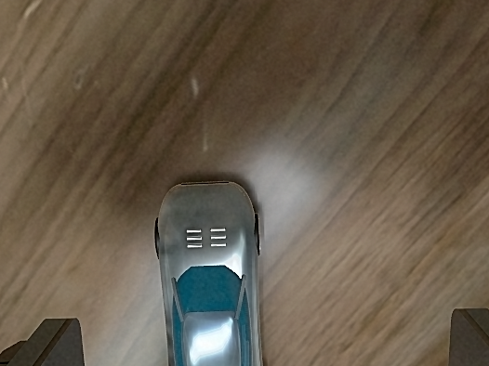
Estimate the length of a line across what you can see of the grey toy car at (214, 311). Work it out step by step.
Real size ≈ 3.0 cm
Edge pixels: (164, 314), (259, 310)
Size in the image = √((259 - 164)² + (314 - 310)²) = 95 px
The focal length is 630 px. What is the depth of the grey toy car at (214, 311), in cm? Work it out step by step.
Distance = focal length · real size / size in the image = 630 · 3.0 / 95 = 19.9 cm
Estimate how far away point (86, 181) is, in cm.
20.5
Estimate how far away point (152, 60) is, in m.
0.195
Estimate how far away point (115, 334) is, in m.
0.218
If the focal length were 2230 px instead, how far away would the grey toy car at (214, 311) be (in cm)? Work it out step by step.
Distance = focal length · real size / size in the image = 2230 · 3.0 / 95 = 70.4 cm
